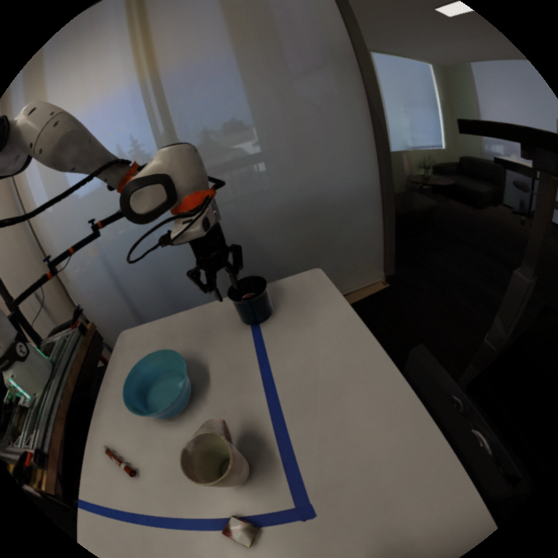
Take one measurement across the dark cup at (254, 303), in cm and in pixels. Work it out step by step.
Actual size ~ 13.0 cm
Endpoints: (242, 278), (263, 321)
Size in pixels = sqrt((263 - 242)**2 + (321 - 278)**2) = 48 px
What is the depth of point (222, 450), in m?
0.294
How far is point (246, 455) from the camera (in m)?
0.308
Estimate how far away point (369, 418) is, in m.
0.318
